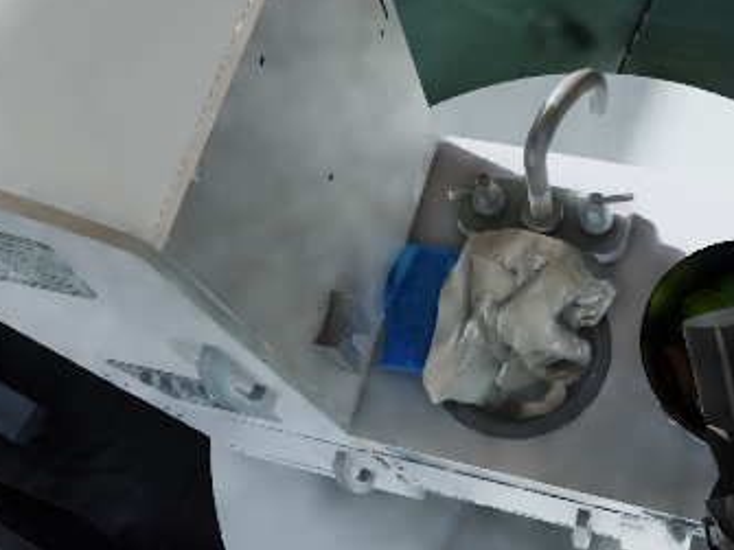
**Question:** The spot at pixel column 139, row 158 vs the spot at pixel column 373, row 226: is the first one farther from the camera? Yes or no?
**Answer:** No

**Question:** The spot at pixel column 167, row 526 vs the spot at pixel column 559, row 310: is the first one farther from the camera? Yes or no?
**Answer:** Yes

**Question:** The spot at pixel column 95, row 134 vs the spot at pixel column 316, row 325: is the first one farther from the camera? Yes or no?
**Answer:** No

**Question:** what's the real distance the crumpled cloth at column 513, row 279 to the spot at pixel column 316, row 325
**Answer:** 183 mm

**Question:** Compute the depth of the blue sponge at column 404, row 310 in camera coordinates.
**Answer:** 842 mm

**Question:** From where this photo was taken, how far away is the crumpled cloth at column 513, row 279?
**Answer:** 798 mm

